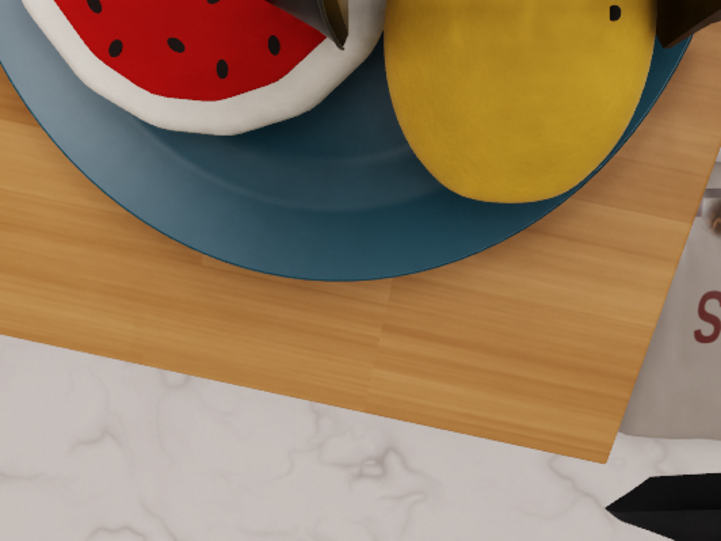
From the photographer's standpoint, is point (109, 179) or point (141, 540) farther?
point (141, 540)

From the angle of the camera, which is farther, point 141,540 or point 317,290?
point 141,540

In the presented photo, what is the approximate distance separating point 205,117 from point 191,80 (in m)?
0.012

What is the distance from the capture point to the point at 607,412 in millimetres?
257

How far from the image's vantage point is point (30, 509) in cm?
46.0

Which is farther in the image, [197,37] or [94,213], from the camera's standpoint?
[94,213]

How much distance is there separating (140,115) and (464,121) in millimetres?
110

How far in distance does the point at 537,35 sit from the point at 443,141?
38mm

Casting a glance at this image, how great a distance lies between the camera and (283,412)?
417mm

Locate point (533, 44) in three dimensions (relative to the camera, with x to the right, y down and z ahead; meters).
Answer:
(0.044, -0.058, 0.154)

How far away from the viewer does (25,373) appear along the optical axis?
1.402 feet

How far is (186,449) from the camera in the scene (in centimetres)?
43.3

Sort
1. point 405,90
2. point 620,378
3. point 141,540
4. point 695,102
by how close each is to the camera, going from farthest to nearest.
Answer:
point 141,540
point 620,378
point 695,102
point 405,90

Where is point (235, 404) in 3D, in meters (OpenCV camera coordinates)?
(-0.085, 0.091, 0.419)

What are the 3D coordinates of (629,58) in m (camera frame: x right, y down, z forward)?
(0.072, -0.056, 0.161)

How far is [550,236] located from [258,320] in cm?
12.5

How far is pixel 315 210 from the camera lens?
0.235 meters

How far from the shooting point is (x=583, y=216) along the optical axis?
0.235 m

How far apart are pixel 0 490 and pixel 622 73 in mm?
495

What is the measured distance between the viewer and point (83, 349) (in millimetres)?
272

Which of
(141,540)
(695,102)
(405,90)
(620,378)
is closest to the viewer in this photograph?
(405,90)

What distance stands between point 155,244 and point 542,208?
15.5 cm

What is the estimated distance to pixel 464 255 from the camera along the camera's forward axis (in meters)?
0.225
